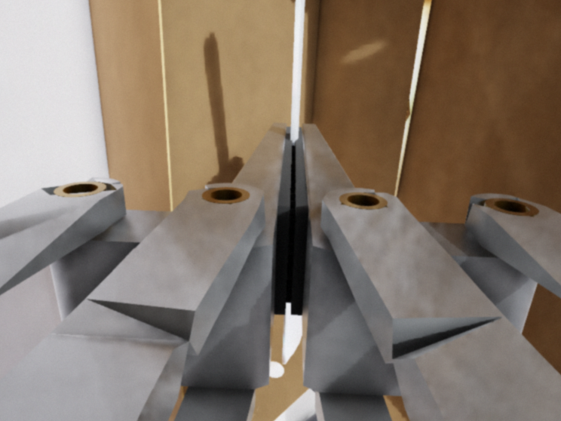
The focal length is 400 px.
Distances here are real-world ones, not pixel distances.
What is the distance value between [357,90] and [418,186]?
0.05 metres

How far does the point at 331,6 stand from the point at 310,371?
16.1cm

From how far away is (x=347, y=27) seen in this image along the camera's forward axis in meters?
0.17

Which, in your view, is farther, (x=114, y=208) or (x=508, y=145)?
(x=508, y=145)

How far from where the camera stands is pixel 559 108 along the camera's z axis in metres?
0.12

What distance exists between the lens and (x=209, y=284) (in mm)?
31

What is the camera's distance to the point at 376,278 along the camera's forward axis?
0.03m

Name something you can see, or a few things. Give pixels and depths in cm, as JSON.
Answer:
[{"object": "white spoon", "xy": [299, 32], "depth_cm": 9.3}]

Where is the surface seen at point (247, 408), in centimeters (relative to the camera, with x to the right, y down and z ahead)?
(-0.4, 2.6, 5.3)

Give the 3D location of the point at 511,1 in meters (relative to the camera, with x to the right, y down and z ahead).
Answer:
(0.074, -0.067, 0.127)

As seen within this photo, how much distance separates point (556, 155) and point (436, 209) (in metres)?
0.05

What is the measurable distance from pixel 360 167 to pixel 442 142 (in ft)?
0.13

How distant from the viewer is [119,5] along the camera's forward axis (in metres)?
0.09

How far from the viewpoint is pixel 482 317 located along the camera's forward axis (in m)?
0.03

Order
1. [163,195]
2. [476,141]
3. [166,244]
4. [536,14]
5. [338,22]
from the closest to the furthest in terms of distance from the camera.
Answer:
1. [166,244]
2. [163,195]
3. [536,14]
4. [476,141]
5. [338,22]

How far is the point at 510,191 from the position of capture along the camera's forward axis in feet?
0.45

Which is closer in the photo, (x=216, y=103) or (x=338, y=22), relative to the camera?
(x=216, y=103)

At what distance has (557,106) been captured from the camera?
0.395 ft
